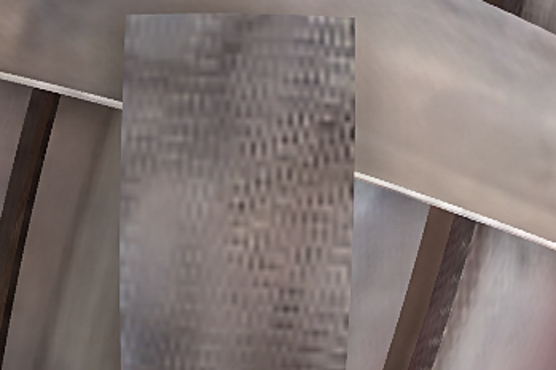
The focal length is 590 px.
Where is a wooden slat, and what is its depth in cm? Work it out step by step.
Location: (262, 112)
Opposite edges: (121, 366), (345, 366)
Span in the image = 345 - 121 = 224 px
True span ≈ 4.0 cm
Distance from the camera = focal length * true span / span in the image = 590 * 4.0 / 224 = 10.5 cm
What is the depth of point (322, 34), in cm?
9.6
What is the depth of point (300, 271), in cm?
10.0
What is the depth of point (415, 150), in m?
0.129
